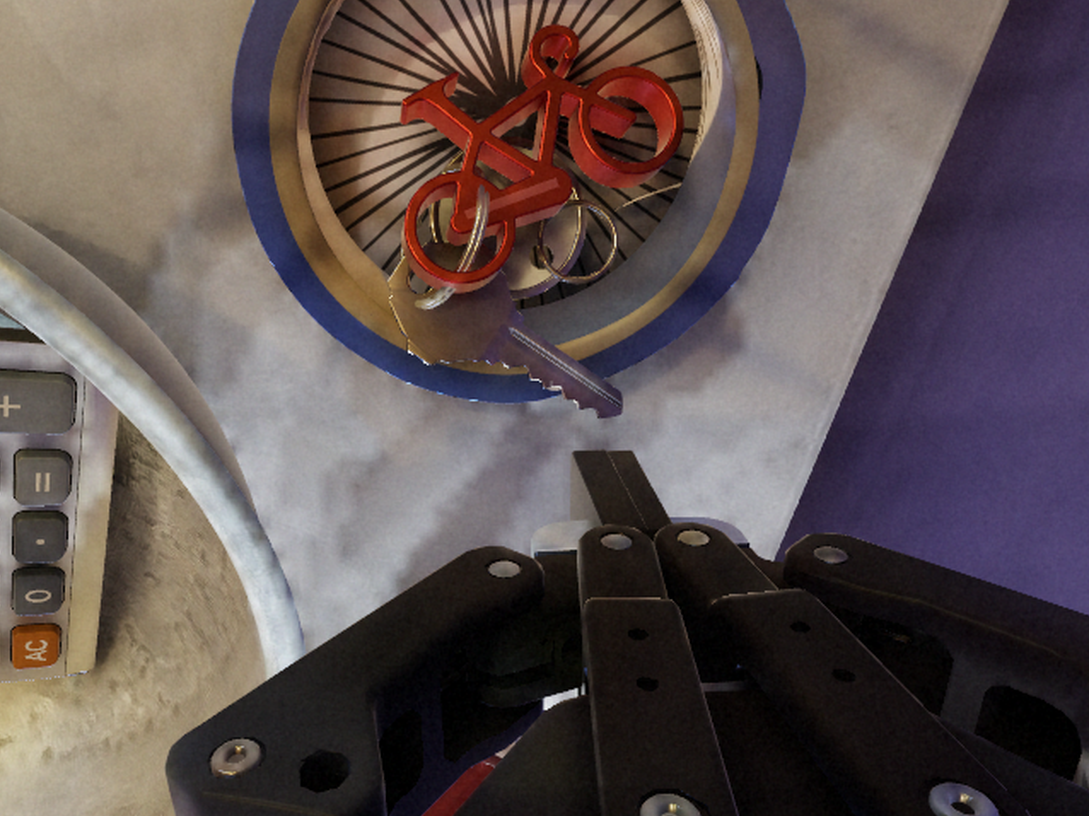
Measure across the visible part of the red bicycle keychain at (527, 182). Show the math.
Real size ≈ 6.1 cm
Edge pixels: (488, 363), (562, 25)
Size in the image = √((562 − 488)² + (363 − 25)²) = 346 px
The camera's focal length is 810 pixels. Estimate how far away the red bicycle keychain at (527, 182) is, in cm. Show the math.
Depth = focal length × real size ÷ size in the image = 810 × 6.1 ÷ 346 = 14.3 cm
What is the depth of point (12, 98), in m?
0.16
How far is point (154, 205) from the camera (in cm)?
17.3
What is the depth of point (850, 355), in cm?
19.5
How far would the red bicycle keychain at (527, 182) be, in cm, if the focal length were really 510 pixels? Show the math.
Depth = focal length × real size ÷ size in the image = 510 × 6.1 ÷ 346 = 9.0 cm
